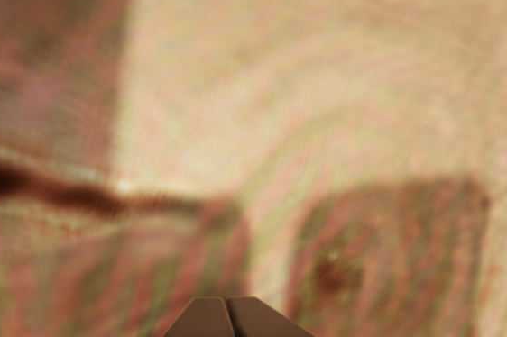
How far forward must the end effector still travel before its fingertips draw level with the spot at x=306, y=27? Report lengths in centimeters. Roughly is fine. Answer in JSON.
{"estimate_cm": 2}
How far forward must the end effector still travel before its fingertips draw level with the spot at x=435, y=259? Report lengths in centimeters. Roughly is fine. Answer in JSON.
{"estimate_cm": 4}
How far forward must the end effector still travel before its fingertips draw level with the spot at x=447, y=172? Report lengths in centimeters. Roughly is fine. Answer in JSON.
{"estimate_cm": 4}
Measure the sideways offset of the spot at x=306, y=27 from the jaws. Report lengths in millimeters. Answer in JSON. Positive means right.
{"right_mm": 14}
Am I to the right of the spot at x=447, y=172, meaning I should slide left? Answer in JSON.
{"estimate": false}
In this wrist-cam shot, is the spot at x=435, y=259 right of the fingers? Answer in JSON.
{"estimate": true}
